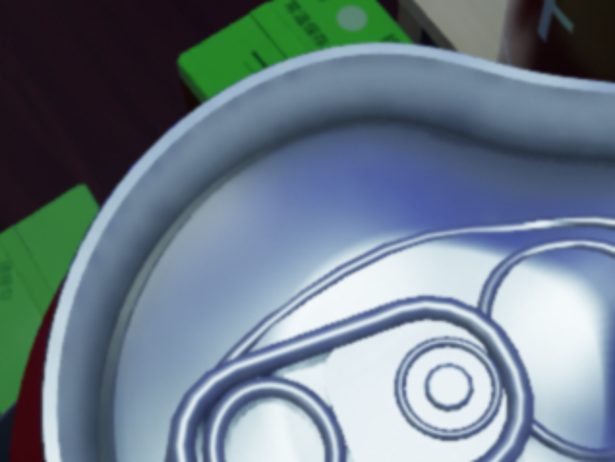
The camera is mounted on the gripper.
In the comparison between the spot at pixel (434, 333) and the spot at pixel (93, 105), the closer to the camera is the spot at pixel (434, 333).
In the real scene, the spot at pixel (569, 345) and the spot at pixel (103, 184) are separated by 35.5 centimeters, point to point.
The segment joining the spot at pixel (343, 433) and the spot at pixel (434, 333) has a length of 0.9 centimeters.
